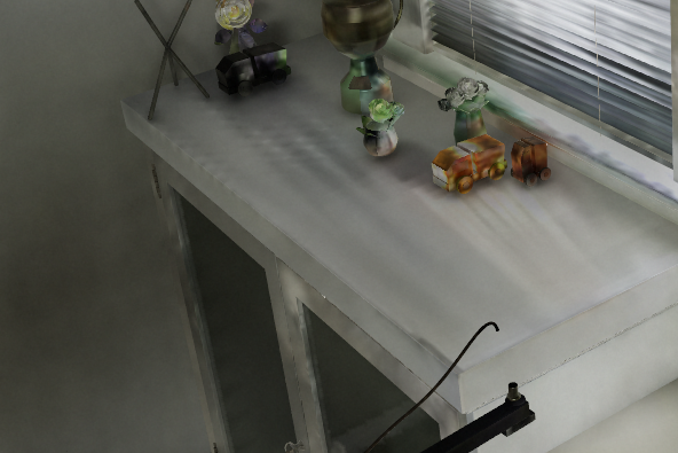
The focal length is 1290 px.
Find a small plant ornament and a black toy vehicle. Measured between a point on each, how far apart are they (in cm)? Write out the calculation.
Small plant ornament: at (384, 120), depth ≈ 215.7 cm
Black toy vehicle: at (235, 76), depth ≈ 242.4 cm
Offset across the image ≈ 30.3 cm
Depth offset = 242.4 − 215.7 = 26.7 cm
Distance = √(offset across the image² + depth offset²) = √(30.3² + 26.7²) = 40.4 cm
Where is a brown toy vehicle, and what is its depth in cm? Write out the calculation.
Position in the image: (531, 158)
Opposite edges: (530, 136), (530, 186)
Span in the image = 186 − 136 = 50 px
Physical span ≈ 7.9 cm
Depth = focal length × physical span / span in the image = 1290 × 7.9 / 50 = 203.8 cm
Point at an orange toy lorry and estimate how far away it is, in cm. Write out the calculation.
Position in the image: (472, 151)
Opposite edges: (432, 180), (505, 149)
Span in the image = √((505 − 432)² + (180 − 149)²) = 79 px
Physical span ≈ 12.4 cm
Depth = focal length × physical span / span in the image = 1290 × 12.4 / 79 = 202.5 cm
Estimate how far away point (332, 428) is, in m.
2.171
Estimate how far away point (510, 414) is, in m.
1.445
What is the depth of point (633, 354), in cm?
182.5
